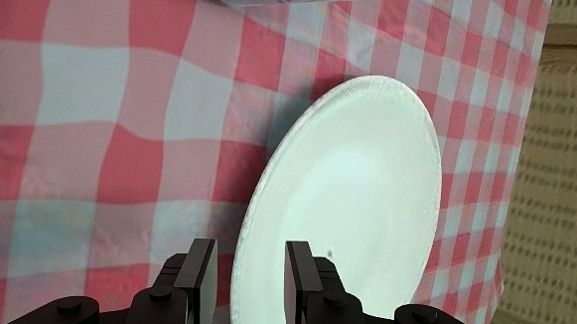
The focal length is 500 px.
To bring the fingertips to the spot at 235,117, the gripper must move 1.0 cm to the left, 3.7 cm up and 10.8 cm forward.
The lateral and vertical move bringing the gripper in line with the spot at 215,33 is 1.9 cm to the left and 7.8 cm up.
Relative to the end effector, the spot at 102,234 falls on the left.
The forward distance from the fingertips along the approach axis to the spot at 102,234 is 6.1 cm.
